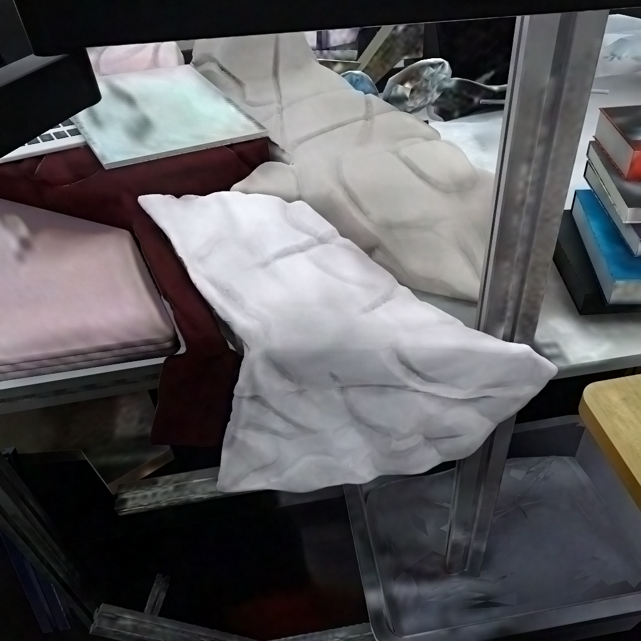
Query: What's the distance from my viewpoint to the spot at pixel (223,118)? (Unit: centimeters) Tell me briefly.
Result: The depth is 83.6 centimeters.
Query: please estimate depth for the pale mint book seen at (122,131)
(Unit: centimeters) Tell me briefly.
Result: 78.6 centimeters.
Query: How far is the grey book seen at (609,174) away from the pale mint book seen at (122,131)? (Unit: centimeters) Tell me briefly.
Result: approx 62.8 centimeters
